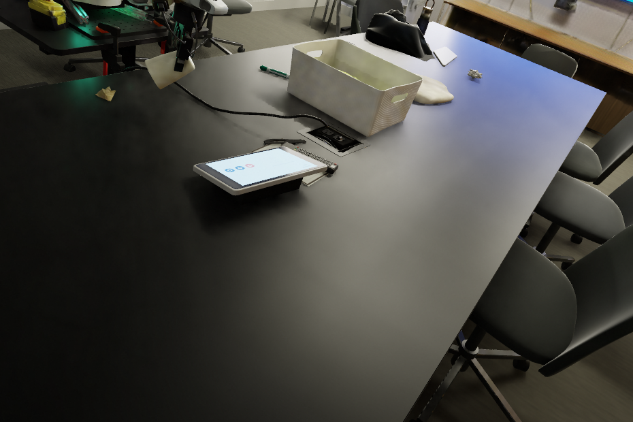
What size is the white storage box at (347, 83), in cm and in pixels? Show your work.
Actual size ≈ 43.7 cm
Edge pixels: (292, 58), (407, 112)
Apparent size = √((407 - 292)² + (112 - 58)²) = 127 px
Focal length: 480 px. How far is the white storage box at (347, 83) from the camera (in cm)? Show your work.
Distance = focal length · actual size / apparent size = 480 · 43.7 / 127 = 165.2 cm
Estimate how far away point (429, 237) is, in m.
1.164
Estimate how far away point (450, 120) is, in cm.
185.7
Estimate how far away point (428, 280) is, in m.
1.032
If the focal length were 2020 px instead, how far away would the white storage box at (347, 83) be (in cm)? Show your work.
Distance = focal length · actual size / apparent size = 2020 · 43.7 / 127 = 695.1 cm
